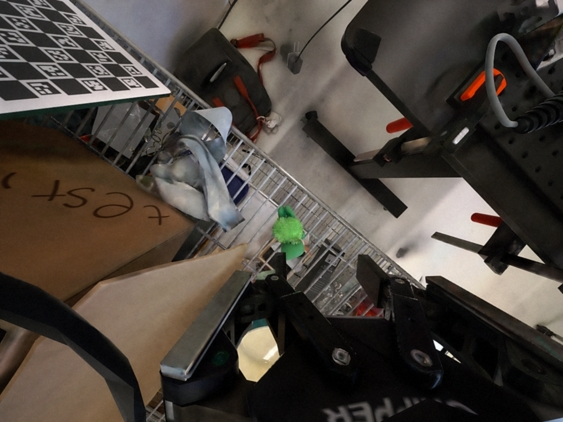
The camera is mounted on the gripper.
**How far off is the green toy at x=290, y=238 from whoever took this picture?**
approx. 276 millimetres

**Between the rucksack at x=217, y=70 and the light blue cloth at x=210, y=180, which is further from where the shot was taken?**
the rucksack

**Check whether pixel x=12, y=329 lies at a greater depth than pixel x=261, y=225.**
no

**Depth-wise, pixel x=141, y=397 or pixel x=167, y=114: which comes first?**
pixel x=141, y=397

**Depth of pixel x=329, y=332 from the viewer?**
approx. 73 millimetres

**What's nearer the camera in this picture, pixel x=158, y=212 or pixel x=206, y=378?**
pixel x=206, y=378

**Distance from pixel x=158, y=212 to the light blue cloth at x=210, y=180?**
approx. 76 millimetres

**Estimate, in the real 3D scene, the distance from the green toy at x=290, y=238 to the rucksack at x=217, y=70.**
approx. 798 millimetres

